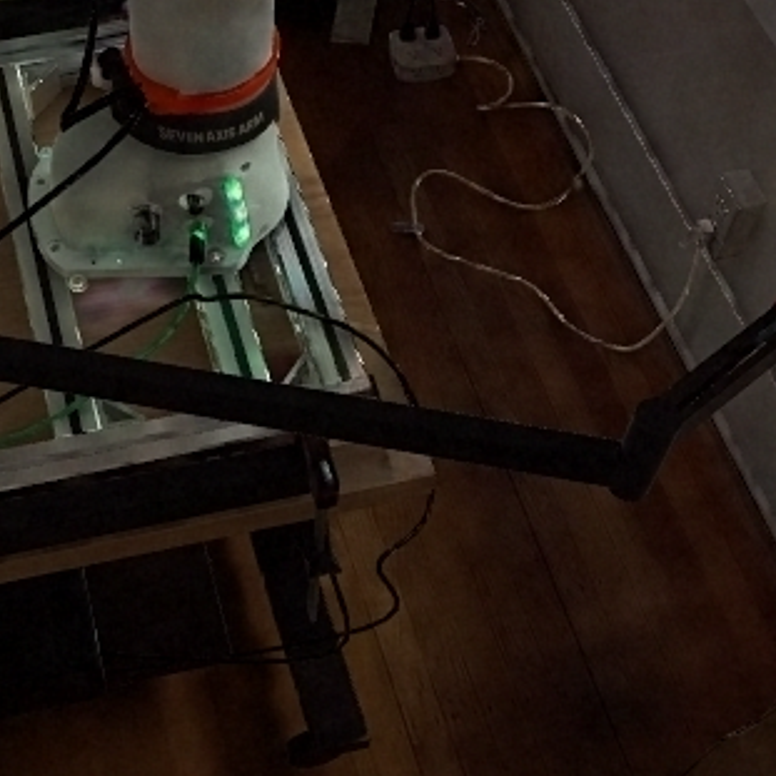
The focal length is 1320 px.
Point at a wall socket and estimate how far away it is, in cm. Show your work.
Pixel: (734, 218)
Edges: (710, 254), (750, 172)
Size in pixels = √((750 - 710)² + (254 - 172)²) = 91 px
True size ≈ 11.8 cm
Depth = focal length × true size / size in pixels = 1320 × 11.8 / 91 = 171.2 cm
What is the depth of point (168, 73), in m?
0.982
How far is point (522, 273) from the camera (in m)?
2.111
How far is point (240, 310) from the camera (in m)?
1.105
